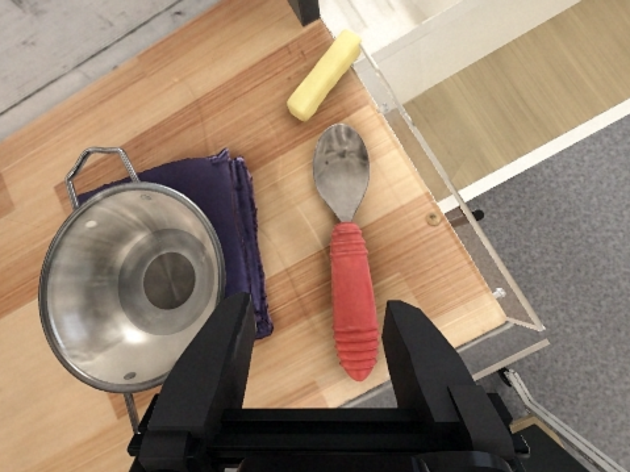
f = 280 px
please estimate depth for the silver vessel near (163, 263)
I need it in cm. 16.0 centimeters
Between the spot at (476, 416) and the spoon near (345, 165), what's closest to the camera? the spot at (476, 416)
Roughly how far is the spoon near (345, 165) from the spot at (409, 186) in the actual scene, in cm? 3.8 centimeters
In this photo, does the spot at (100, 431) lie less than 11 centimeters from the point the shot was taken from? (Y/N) N
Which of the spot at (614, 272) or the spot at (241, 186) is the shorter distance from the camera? the spot at (241, 186)
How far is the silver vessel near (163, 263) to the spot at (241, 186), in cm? 6.3 centimeters
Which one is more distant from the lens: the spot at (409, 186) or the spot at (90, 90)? the spot at (90, 90)
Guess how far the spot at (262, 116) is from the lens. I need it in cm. 17.0 centimeters
